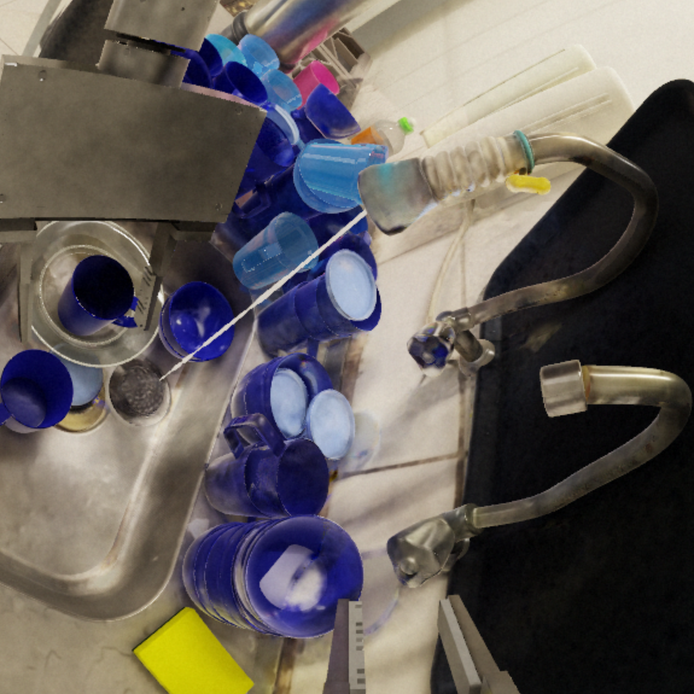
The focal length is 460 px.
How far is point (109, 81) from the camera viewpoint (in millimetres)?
166

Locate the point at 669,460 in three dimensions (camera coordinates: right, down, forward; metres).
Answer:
(0.188, 0.066, 0.218)

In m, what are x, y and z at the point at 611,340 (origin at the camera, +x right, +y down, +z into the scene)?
(0.201, -0.005, 0.311)

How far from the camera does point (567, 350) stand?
1.188 ft

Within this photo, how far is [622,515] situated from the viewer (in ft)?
0.770

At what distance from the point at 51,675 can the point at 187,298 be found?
0.495m

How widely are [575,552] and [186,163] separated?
0.335m

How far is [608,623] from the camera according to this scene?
0.202 metres

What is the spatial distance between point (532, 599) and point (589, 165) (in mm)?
294

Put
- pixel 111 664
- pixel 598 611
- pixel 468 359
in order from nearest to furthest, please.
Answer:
1. pixel 598 611
2. pixel 111 664
3. pixel 468 359

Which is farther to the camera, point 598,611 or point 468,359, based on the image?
point 468,359

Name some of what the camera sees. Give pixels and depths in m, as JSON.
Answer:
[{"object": "clear blue cup", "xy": [286, 229], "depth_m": 0.605}, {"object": "blue mug", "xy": [301, 490], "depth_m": 0.467}]

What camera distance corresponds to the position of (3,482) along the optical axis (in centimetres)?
38.3

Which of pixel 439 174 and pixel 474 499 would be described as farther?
pixel 474 499

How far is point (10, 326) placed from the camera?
438 millimetres

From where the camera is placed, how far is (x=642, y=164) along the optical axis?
329mm

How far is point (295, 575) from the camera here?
1.268 feet

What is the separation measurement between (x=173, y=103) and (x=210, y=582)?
0.364 m
